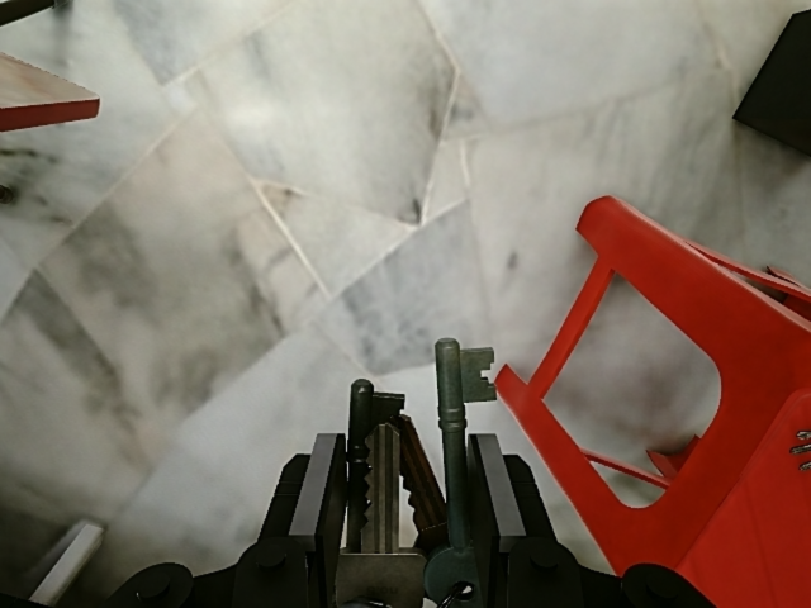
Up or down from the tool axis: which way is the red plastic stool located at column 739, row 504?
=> down
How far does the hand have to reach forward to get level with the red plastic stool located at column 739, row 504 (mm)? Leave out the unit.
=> 228
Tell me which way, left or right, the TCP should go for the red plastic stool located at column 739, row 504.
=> right
